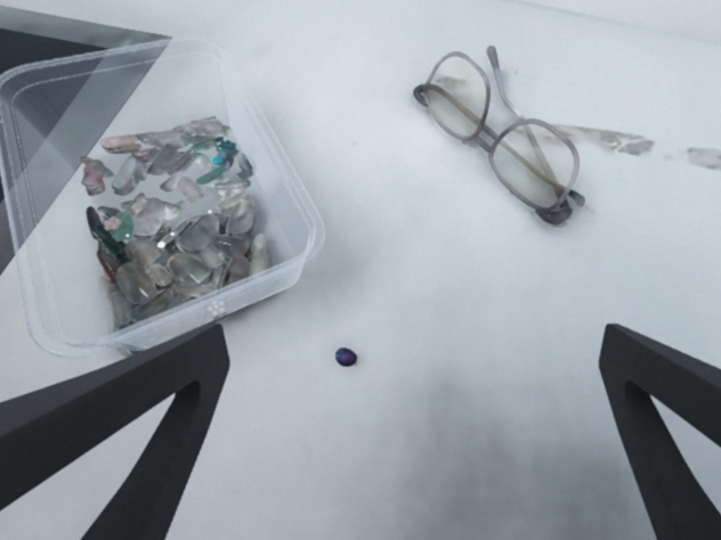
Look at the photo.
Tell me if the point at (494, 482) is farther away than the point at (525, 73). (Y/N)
N.

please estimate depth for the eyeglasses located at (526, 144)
25.1 centimetres.

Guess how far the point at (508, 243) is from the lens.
25.8 centimetres.

